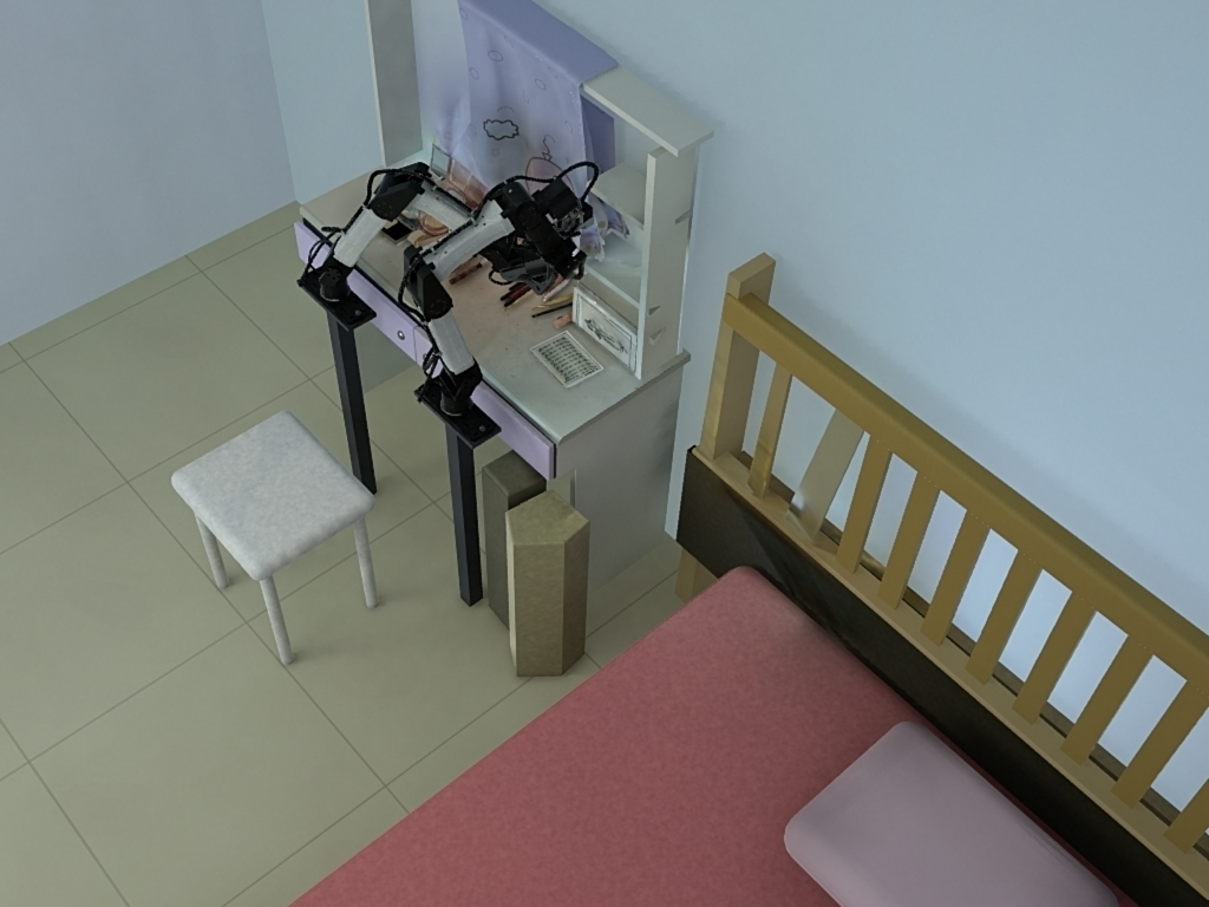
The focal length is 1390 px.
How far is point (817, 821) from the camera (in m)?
2.68
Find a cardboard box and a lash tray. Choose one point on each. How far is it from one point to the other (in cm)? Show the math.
Cardboard box: pixel (546, 621), depth ≈ 329.5 cm
Lash tray: pixel (566, 348), depth ≈ 318.9 cm
Difference in the image plane ≈ 63.9 cm
Depth difference = 329.5 - 318.9 = 10.6 cm
Straight-line distance = sqrt(difference in the image plane^2 + depth difference^2) = sqrt(63.9^2 + 10.6^2) = 64.8 cm
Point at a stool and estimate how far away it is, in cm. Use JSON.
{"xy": [293, 511], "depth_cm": 322.3}
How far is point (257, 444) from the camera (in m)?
3.35
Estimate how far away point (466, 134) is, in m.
3.32
